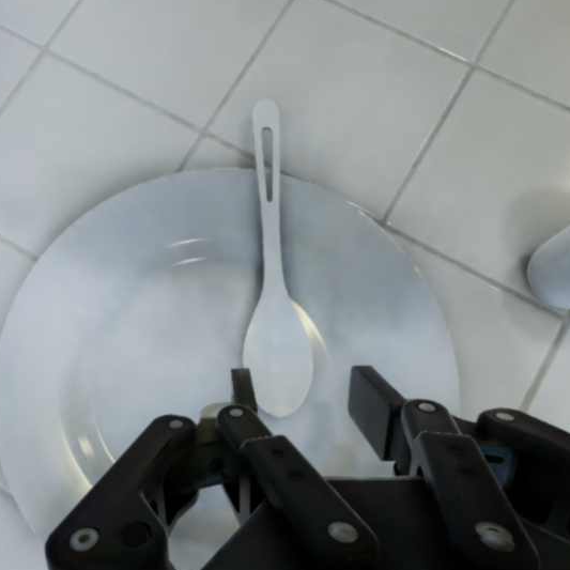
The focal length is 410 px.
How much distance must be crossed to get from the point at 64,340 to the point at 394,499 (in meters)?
0.158

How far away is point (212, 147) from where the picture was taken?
0.249m

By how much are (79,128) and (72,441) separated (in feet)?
0.584

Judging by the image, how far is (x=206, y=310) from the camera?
20.5 cm

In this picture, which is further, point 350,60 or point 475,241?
point 350,60

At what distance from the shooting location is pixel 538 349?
23.9 cm

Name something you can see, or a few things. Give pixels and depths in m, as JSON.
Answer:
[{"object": "white spoon", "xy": [283, 391], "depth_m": 0.195}]

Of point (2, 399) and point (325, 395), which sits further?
point (325, 395)

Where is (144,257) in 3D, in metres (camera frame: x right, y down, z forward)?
(-0.072, -0.012, 0.202)

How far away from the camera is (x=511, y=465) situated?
0.407 ft

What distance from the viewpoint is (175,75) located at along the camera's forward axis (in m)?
0.261

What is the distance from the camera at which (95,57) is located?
0.257 m

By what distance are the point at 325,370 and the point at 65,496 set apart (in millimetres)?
136

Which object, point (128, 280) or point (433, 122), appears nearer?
point (128, 280)

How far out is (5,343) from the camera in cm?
16.4

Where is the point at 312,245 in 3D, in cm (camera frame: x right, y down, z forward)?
(0.9, -1.5, 21.7)

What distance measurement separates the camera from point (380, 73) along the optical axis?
284mm

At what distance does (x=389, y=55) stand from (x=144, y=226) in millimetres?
178
